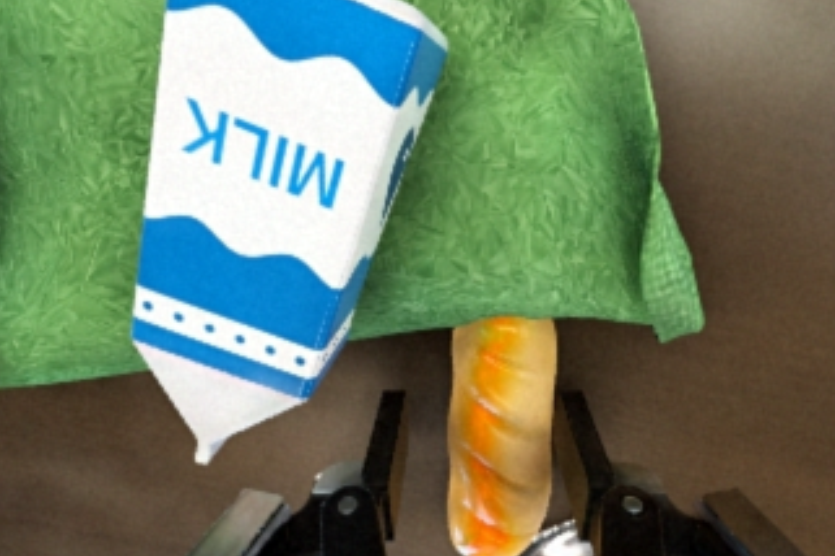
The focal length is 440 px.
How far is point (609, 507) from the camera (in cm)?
9.5
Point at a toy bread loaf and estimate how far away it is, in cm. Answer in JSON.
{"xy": [518, 419], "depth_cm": 11.5}
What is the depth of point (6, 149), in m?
0.115
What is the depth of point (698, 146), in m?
0.110
